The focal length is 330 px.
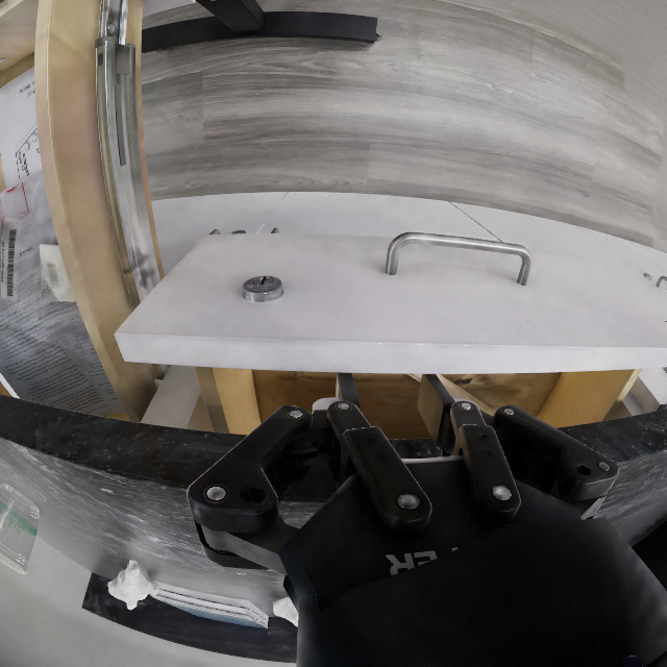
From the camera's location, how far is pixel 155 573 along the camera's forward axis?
0.30m

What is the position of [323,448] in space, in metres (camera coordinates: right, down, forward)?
(-0.004, 0.043, 0.119)

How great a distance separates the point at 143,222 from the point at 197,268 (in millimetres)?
55

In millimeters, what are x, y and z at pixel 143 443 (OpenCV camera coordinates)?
(-107, 62, 158)

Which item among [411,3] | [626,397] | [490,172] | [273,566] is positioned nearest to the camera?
[273,566]

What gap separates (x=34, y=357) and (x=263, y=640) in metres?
0.63

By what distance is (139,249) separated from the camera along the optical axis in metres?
0.20

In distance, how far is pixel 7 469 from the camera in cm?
17.0

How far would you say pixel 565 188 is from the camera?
807 millimetres

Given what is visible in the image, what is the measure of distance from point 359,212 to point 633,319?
20.10 inches

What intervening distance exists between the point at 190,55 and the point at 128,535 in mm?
1037

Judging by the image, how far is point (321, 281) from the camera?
0.20 m

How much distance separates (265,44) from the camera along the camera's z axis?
61.4 centimetres

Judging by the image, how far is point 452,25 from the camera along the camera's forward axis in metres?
0.56

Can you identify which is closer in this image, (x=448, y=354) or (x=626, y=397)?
(x=448, y=354)

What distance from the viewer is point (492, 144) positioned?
0.76 meters

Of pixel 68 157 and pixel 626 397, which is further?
pixel 626 397

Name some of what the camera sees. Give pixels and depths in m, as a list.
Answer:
- white crumpled tissue [129, 586]: 0.229 m
